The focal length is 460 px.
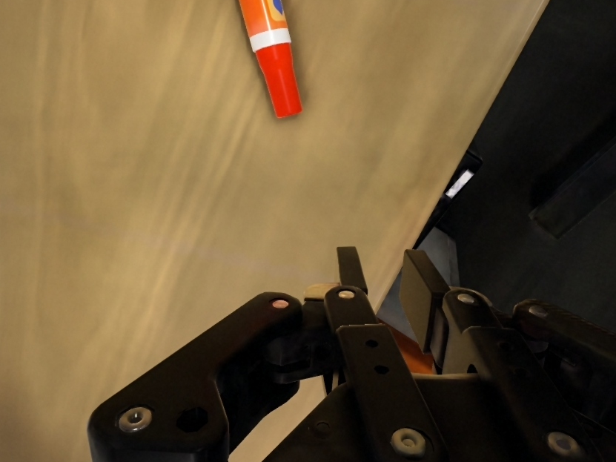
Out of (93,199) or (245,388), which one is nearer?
(245,388)

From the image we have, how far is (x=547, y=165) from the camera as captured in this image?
93.2cm

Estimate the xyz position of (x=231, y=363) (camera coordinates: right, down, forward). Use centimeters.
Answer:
(-1.6, 2.8, 9.8)

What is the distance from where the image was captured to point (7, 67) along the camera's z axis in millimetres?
233

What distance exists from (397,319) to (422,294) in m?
0.452

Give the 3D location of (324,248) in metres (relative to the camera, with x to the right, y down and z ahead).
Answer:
(0.008, 0.009, 0.220)

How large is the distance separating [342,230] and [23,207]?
178 millimetres

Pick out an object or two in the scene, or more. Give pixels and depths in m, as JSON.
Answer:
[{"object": "orange marker", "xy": [257, 4], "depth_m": 0.176}]

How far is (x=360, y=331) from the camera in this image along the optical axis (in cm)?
10.0

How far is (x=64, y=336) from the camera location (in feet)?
0.935

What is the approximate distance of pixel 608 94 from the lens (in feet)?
2.827

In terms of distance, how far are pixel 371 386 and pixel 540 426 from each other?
0.029 metres

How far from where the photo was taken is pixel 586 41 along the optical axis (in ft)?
2.769

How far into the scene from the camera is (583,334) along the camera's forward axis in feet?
0.362

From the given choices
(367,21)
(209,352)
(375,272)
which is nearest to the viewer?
(209,352)

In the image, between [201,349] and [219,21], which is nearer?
[201,349]

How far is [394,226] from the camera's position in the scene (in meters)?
0.207

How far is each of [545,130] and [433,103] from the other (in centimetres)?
86.0
